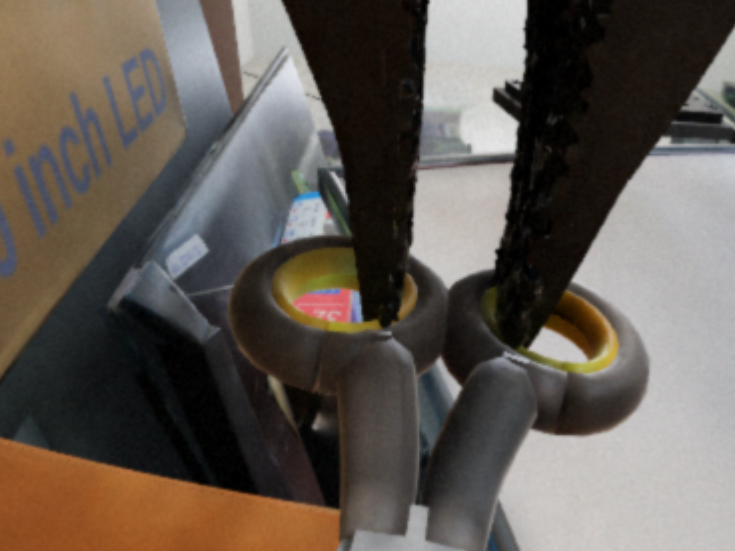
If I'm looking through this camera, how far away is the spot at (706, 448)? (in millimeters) ~164mm
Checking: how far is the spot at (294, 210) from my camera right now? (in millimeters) ~1112mm
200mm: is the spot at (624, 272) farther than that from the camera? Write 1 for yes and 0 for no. 1
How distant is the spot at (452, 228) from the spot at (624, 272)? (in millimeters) ~79mm
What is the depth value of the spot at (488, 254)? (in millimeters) ~248mm
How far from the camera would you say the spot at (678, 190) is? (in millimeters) ~313mm
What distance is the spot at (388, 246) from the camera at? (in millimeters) ~79mm
